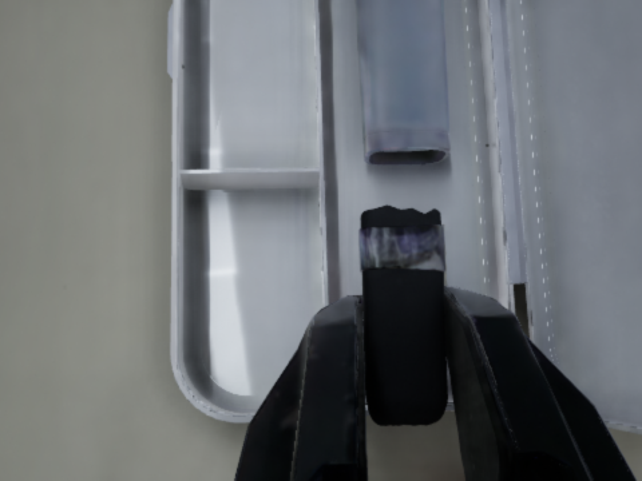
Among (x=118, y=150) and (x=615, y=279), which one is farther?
(x=118, y=150)

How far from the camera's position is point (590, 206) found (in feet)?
0.393

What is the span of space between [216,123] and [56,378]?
0.084 meters

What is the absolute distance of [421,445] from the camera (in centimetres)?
14.5

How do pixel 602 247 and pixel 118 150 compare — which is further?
pixel 118 150

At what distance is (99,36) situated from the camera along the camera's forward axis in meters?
0.160

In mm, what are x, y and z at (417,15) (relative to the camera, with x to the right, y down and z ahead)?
(27, -62, 139)

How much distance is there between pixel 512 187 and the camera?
0.442ft

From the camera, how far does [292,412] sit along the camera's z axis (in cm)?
7.0

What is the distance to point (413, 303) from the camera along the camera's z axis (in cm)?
9.3

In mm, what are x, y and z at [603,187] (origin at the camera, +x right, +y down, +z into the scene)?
(67, -12, 117)

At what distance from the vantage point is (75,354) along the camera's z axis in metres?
0.148

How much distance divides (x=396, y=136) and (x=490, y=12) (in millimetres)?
46

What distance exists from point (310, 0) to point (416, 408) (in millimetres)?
127

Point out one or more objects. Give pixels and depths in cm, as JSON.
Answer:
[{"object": "small black block", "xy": [400, 357], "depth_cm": 9.2}]

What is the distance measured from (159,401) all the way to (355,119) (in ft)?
0.323

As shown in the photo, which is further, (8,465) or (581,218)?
(8,465)

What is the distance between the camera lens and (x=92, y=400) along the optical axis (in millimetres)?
147
